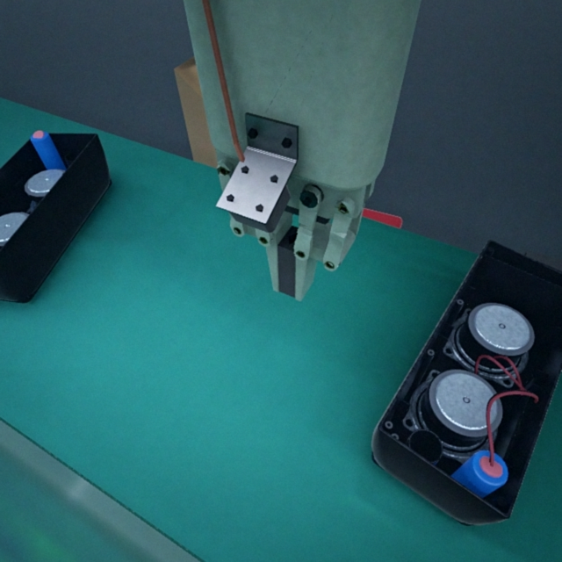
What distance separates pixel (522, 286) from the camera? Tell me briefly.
The camera is separated from pixel (522, 286) by 15.1 inches.
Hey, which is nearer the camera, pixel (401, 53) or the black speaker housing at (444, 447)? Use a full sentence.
Measured from the camera, the closer of pixel (401, 53) and the black speaker housing at (444, 447) is pixel (401, 53).
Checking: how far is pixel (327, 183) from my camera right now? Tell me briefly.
The range from the camera to pixel (327, 183) is 8.0 inches.
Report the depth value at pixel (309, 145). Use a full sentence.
Relative to the camera, pixel (309, 145) sits at a depth of 7.5 inches.
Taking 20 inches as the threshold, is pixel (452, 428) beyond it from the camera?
Nope
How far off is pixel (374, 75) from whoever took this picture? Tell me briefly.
Along the camera's viewing axis, pixel (374, 75) is 6.2 inches out.
